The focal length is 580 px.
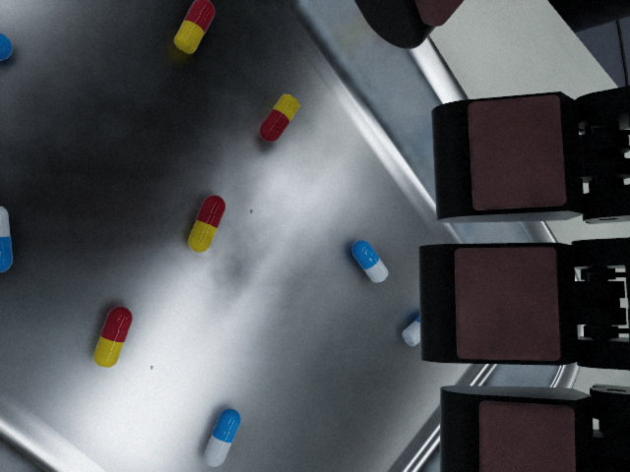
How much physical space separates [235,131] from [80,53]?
0.05m

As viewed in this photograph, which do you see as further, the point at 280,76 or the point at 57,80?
the point at 280,76

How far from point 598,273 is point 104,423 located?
0.15 meters

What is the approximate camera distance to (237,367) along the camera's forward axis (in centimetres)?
20.2

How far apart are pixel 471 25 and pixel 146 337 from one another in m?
0.18

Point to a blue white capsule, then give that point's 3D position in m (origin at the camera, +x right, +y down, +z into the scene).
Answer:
[364,257], at (0.018, 0.008, 0.214)

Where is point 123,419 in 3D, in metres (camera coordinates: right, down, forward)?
(-0.061, 0.059, 0.185)

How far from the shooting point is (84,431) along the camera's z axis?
0.590 feet

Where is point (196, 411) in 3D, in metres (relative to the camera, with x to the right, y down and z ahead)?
(-0.040, 0.060, 0.196)

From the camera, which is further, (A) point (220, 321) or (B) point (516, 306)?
(A) point (220, 321)

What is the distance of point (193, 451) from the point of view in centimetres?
19.6

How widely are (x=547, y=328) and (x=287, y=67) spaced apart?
0.13 m

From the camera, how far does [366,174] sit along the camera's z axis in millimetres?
221

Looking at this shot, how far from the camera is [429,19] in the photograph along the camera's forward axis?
103mm

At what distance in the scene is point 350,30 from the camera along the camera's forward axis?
0.20 meters

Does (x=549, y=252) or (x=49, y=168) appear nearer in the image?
(x=549, y=252)

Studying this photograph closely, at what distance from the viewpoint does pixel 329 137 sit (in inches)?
8.39

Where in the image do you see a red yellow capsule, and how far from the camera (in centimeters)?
[283, 107], 19.5 centimeters

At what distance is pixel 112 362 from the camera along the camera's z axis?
0.17 m
